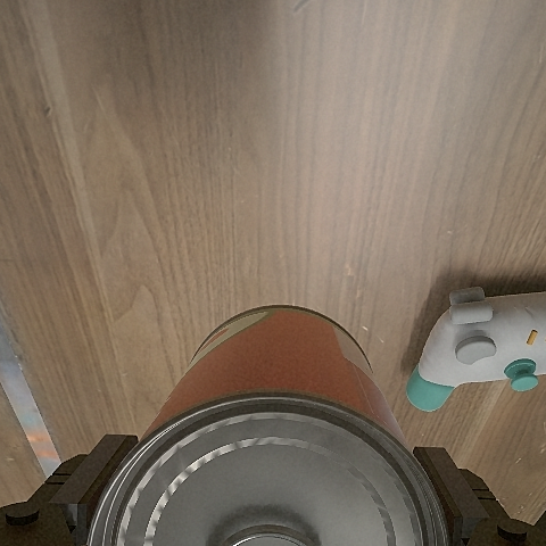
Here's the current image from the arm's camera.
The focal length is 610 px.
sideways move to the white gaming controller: right 14 centimeters
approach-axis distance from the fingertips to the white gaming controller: 21 centimeters
